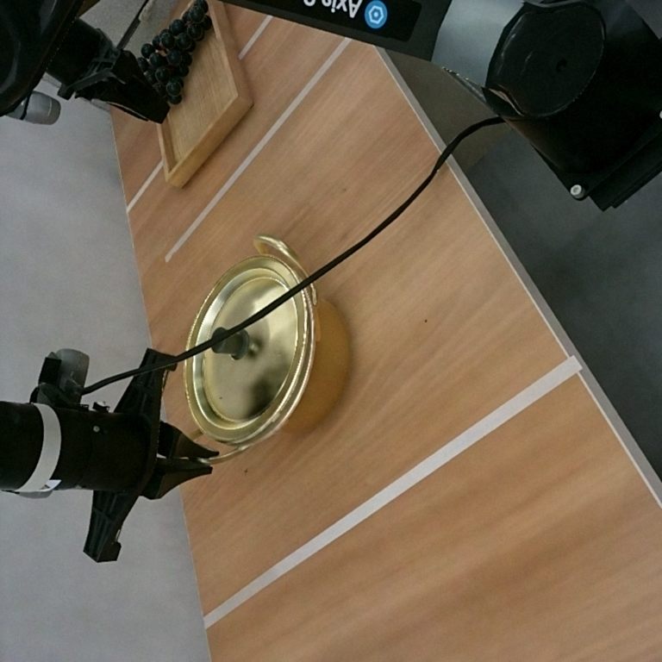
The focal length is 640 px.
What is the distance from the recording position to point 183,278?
812 millimetres

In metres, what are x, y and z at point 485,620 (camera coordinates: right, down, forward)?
(0.104, 0.194, 0.432)

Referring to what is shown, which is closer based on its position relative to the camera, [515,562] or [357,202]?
[515,562]

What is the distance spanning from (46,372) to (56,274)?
13.28 inches

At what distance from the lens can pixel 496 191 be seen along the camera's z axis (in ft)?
4.64

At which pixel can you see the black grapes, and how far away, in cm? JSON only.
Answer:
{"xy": [171, 69], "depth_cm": 89.8}

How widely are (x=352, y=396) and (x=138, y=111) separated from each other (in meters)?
0.35

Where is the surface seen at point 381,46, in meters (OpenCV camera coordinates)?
(0.025, -0.141, 0.319)

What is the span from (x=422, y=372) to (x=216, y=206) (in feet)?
1.31

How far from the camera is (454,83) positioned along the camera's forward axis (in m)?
1.28

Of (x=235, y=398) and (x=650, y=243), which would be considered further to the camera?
(x=650, y=243)

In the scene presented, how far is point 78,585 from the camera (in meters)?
0.57

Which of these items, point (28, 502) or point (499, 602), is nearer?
point (499, 602)

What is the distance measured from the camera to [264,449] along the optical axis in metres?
0.63

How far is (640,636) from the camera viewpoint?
36.5 centimetres

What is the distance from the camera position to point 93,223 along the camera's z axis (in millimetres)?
903

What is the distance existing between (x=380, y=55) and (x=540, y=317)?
1.111 ft

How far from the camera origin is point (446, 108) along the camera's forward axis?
51.91 inches
